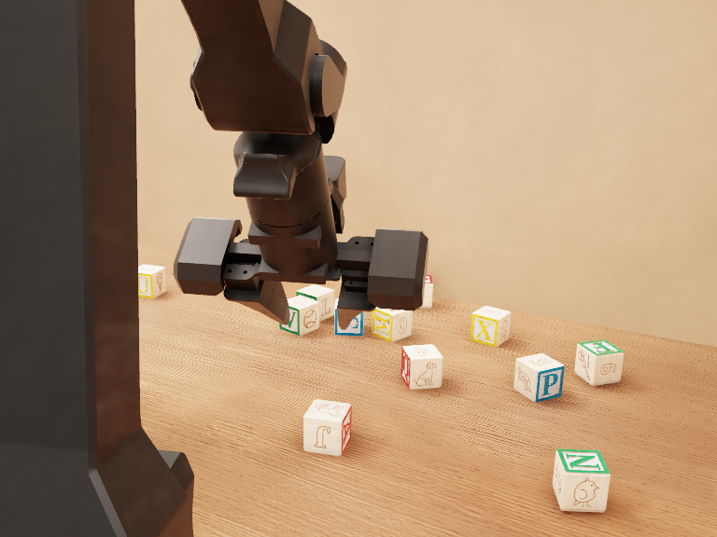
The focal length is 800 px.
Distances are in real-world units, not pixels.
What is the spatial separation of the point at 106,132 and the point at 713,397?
0.617m

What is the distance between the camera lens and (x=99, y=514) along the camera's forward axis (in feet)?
0.787

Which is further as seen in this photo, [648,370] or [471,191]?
[471,191]

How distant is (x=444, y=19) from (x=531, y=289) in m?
0.303

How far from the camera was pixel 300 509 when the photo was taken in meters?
0.524

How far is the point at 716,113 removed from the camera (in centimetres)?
74.5

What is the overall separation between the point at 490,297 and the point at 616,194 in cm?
18.0

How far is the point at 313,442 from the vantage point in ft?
1.931

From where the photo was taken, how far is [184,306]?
0.879 metres

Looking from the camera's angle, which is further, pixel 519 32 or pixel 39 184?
pixel 519 32

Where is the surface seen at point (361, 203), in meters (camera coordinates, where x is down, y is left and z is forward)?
(-0.076, -0.004, 0.935)

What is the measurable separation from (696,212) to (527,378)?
25.6 cm

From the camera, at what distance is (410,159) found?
0.893 m

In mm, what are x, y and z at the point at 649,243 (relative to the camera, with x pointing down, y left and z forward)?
(-25, -293, 803)

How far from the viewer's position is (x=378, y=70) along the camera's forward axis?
34.69 inches

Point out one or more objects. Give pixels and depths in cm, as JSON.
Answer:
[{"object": "white cube", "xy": [572, 467], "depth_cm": 52.2}]

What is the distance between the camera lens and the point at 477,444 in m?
0.609

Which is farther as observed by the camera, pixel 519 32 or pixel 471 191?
pixel 471 191
